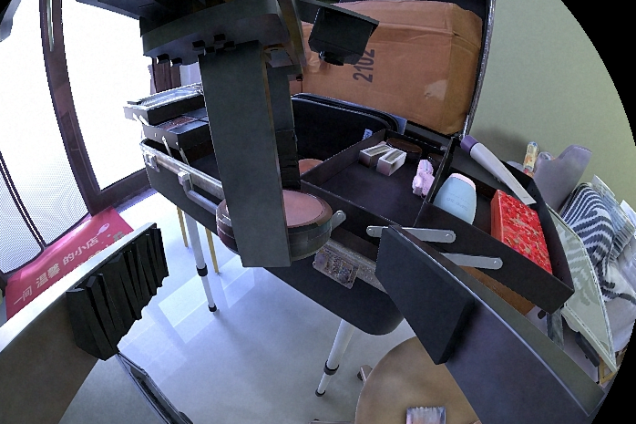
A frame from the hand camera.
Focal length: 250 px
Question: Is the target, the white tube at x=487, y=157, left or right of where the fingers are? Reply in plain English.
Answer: Right for the white tube at x=487, y=157.

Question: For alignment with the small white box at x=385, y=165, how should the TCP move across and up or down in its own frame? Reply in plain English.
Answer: To center the small white box at x=385, y=165 on the tool axis, the gripper moves 14.2 cm to the right and 1.9 cm up.

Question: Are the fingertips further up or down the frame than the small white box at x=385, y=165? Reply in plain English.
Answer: The fingertips are further down in the frame.

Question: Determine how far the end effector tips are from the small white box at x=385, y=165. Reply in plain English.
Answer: Around 26.7 cm to the small white box at x=385, y=165.

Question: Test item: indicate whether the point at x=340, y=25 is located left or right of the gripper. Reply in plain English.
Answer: Right, I think.

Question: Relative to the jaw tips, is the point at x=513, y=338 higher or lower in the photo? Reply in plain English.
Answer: In the photo, the point at x=513, y=338 appears lower than the jaw tips.

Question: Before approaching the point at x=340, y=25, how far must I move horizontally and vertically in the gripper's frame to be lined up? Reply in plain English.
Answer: To line the gripper up with the point at x=340, y=25 in its own frame, it should move 2.8 cm to the right and 9.0 cm up.

